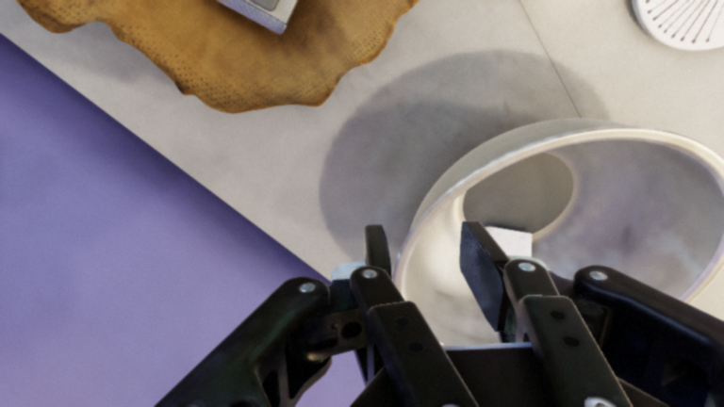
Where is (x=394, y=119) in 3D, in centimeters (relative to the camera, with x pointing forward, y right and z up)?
(26.7, 2.0, 5.3)

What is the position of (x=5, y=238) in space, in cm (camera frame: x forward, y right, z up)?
(18.8, -15.7, -1.6)

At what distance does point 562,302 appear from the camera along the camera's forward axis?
0.329 feet

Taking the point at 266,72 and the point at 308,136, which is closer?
the point at 266,72

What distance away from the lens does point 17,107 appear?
0.23 meters

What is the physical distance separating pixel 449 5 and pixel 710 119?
7.67 inches

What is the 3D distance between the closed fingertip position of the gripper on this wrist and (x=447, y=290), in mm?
163

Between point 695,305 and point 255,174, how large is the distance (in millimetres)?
420

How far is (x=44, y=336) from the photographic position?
0.587 ft

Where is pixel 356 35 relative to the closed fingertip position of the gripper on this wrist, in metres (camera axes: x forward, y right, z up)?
(0.023, -0.026, 0.093)

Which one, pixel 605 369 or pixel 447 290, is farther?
pixel 447 290

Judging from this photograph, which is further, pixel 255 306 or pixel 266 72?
pixel 255 306

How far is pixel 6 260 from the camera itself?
0.18 meters

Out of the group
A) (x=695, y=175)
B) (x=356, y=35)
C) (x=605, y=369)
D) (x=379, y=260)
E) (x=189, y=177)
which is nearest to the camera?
(x=605, y=369)

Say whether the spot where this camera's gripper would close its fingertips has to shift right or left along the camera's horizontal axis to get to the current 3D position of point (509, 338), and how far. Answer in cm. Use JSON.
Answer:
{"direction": "right", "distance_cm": 2.1}

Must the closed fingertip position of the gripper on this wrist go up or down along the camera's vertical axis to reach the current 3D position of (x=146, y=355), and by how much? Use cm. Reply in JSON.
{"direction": "down", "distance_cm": 5.9}

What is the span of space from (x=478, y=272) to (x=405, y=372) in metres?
0.07

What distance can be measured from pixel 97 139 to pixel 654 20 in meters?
0.33

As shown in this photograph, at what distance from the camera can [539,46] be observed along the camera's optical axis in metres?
0.24

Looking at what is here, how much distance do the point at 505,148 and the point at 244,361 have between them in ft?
0.56

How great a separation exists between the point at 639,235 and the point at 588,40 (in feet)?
0.46

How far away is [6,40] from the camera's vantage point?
0.25 meters

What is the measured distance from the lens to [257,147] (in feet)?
0.90

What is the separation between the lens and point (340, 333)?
0.12 meters

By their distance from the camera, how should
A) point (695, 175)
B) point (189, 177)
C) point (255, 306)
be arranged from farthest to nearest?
1. point (189, 177)
2. point (255, 306)
3. point (695, 175)

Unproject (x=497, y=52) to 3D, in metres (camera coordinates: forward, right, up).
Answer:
(0.244, 0.077, 0.087)

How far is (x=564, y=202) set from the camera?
0.31 metres
